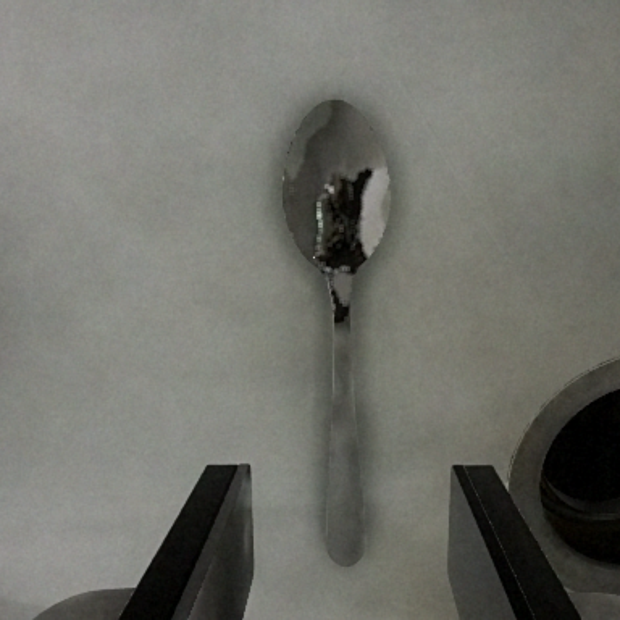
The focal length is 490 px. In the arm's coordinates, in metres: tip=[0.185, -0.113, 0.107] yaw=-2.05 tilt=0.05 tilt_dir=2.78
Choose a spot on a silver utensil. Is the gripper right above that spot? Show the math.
Silver utensil: pixel (351, 196)
Spot straight below the gripper: (340, 358)
Error right in the image ~ 0.003 m
Error up in the image ~ 0.055 m
Image right, in the arm's axes = (cos(yaw), sin(yaw)) = (cos(-2.05), sin(-2.05)) = (-0.461, -0.887)
Image up, in the arm's axes = (-sin(yaw), cos(yaw)) = (0.887, -0.461)
Move = error right * image right + error up * image up = 0.003 * (-0.461, -0.887) + 0.055 * (0.887, -0.461) = (0.047, -0.028) m
Goal = tip + move = (0.185, -0.113) + (0.047, -0.028) = (0.232, -0.141) m
Length of the move = sqrt(0.047**2 + (-0.028)**2) = 0.055 m
Lined up (within 0.02 m)? 0.055 >= 0.02, so no
